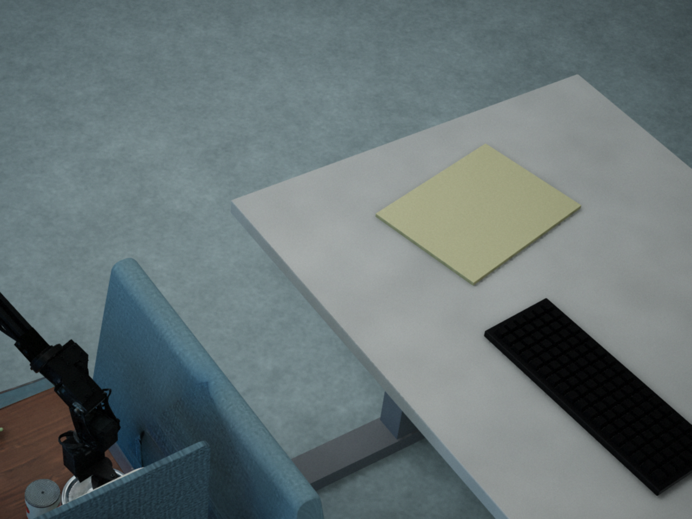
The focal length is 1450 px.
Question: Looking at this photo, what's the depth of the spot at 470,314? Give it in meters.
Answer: About 2.21 meters.

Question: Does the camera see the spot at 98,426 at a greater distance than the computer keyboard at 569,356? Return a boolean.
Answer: False

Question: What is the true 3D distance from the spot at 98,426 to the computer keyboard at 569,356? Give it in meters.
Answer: About 0.72 meters.

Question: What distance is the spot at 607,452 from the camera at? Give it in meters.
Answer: About 2.04 meters.

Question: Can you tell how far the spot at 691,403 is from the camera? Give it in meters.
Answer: About 2.12 meters.

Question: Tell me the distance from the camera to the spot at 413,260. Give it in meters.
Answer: About 2.29 meters.

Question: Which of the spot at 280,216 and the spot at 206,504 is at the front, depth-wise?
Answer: The spot at 206,504.

